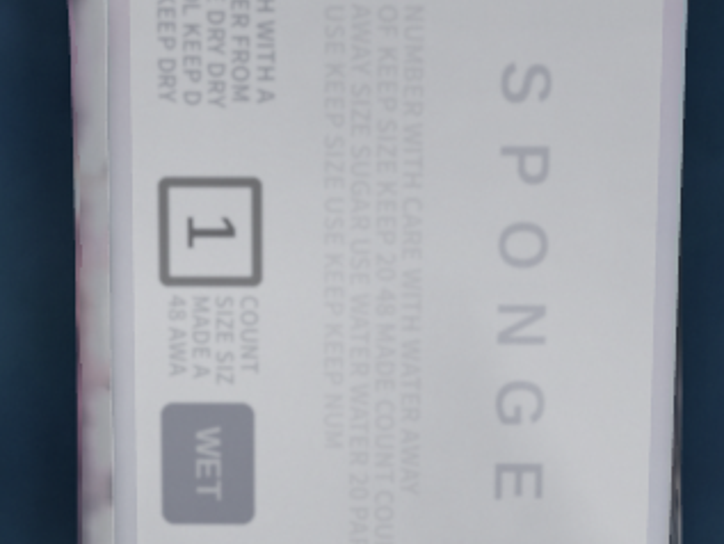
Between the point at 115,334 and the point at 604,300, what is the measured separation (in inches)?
2.31

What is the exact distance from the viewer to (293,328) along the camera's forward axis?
205 millimetres

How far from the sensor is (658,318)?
206 millimetres

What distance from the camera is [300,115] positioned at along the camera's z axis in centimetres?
20.1

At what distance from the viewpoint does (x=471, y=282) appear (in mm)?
204

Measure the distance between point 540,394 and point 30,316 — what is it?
0.07m

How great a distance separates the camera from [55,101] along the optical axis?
9.13 inches

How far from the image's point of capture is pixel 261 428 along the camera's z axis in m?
0.21

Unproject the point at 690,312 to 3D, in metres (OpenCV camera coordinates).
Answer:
(0.045, 0.006, 0.238)

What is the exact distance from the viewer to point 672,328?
0.679 feet

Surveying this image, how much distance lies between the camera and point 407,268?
20.4 centimetres

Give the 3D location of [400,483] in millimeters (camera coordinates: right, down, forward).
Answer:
(5, 26, 208)

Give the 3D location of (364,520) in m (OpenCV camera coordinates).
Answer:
(0.000, 0.030, 0.209)

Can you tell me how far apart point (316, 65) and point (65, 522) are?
0.267 feet

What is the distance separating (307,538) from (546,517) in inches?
1.15

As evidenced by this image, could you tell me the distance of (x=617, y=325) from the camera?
205 millimetres

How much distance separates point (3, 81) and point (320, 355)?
0.06 metres

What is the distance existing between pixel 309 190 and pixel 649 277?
4.2cm
